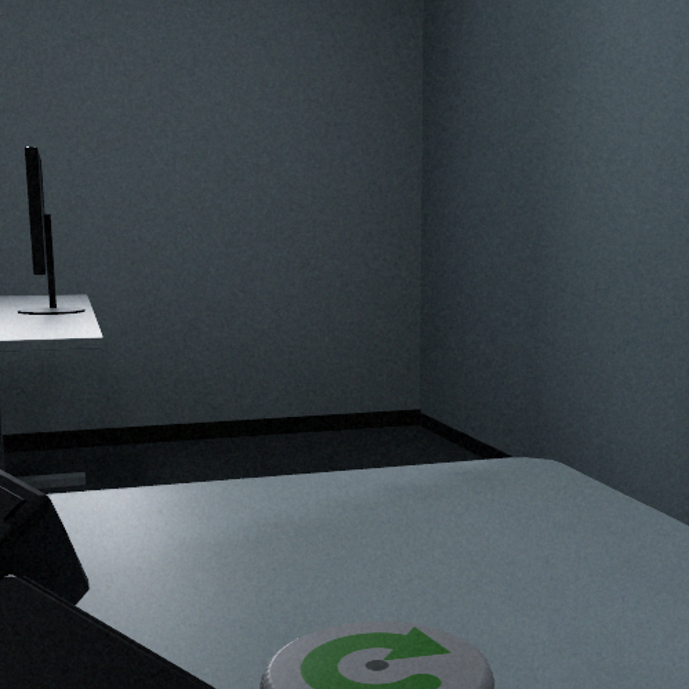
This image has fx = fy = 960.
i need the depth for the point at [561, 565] Depth: 828 mm.
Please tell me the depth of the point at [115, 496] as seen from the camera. 1065 mm or so.
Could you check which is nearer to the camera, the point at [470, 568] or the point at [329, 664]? The point at [329, 664], by the look of it.
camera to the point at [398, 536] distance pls 914 mm or so.
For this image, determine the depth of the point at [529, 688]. Somewhere near 603 mm.
